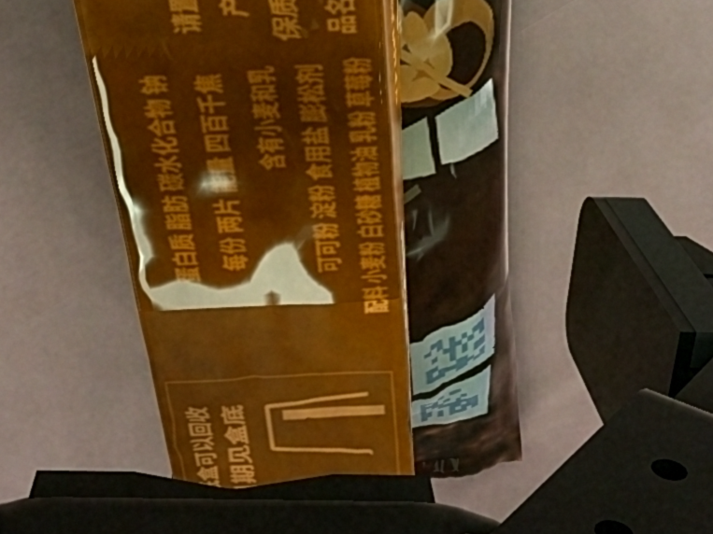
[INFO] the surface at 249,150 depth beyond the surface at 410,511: 103 millimeters
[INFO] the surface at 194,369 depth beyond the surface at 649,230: 79 millimeters
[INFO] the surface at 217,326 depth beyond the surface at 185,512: 124 millimeters
